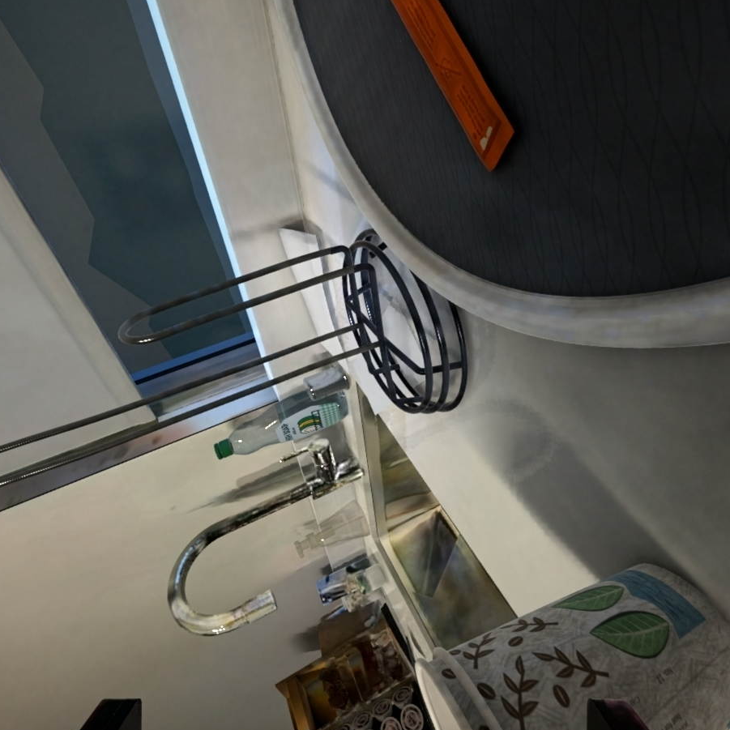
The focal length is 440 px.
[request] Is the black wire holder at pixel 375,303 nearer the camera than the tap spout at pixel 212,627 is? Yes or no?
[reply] yes
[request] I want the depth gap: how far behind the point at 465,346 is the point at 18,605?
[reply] Close to 48.7 centimetres.
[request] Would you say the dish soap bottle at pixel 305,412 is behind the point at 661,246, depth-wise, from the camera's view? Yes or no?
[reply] yes
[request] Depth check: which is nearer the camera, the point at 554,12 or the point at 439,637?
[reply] The point at 554,12 is the nearer one.
